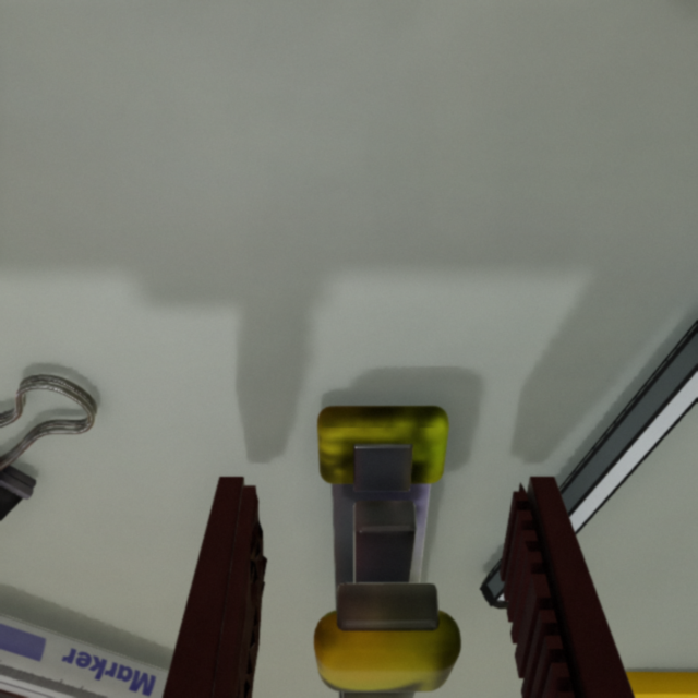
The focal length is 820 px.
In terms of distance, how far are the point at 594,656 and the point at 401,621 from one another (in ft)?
0.091

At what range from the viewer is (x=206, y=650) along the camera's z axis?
105 mm

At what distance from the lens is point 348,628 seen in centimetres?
11.8

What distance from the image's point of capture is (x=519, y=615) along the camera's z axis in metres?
0.125

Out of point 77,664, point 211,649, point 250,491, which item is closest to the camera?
point 211,649

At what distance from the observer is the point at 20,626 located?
0.602ft

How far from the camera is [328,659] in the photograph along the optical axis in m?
0.118

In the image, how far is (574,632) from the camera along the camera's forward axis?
10.7 centimetres

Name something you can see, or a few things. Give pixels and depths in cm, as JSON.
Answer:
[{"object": "black binder clip", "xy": [10, 488], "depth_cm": 14.7}, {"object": "grey pencil", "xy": [606, 466], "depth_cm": 13.9}]

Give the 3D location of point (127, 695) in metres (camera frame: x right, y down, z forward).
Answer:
(-0.053, 0.082, 0.194)

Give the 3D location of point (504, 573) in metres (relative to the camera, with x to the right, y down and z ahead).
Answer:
(0.026, 0.038, 0.138)

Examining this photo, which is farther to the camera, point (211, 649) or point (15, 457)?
point (15, 457)

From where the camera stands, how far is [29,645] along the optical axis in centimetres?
18.2

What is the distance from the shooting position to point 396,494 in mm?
148

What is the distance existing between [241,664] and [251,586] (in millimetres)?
12

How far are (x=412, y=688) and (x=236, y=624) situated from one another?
3.8 centimetres

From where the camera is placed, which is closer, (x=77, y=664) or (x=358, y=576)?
(x=358, y=576)
